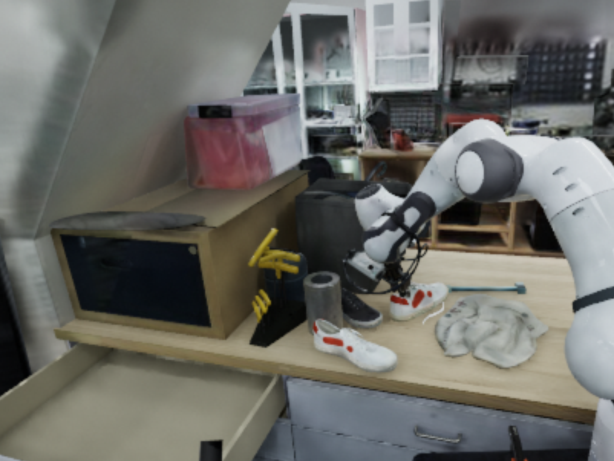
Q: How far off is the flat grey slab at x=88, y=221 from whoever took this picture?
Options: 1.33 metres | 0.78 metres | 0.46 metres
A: 1.33 metres
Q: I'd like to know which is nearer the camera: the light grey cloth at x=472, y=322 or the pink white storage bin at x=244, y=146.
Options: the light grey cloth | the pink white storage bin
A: the light grey cloth
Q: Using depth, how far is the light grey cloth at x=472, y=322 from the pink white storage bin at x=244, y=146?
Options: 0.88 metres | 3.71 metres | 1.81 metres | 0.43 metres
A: 0.88 metres
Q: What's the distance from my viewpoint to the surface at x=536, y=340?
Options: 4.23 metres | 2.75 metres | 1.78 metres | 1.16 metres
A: 1.16 metres
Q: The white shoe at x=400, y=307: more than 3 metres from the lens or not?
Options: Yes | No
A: No
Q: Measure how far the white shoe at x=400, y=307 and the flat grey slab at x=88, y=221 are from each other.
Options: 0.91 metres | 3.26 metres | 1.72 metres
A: 0.91 metres
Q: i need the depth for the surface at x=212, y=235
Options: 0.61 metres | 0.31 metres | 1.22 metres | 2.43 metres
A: 1.22 metres
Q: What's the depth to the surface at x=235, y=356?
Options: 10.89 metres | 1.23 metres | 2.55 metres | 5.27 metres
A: 1.23 metres
